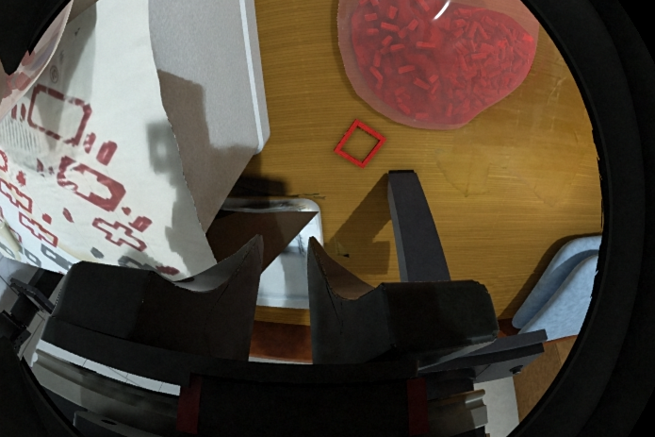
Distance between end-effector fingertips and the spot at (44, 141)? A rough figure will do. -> approx. 17 centimetres
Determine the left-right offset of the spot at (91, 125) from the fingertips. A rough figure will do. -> 10 centimetres left
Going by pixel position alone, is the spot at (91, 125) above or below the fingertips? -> above
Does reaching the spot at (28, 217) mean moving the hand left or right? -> left
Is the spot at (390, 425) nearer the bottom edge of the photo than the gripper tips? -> yes
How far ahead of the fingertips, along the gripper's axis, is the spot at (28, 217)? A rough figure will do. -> approx. 2 centimetres
